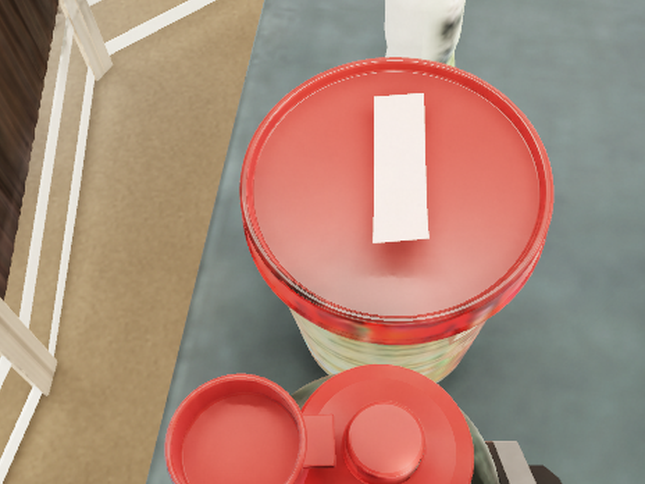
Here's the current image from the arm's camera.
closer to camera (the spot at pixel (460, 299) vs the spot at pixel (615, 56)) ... spot at pixel (460, 299)
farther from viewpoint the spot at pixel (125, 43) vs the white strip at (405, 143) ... spot at pixel (125, 43)
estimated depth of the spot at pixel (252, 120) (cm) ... 49
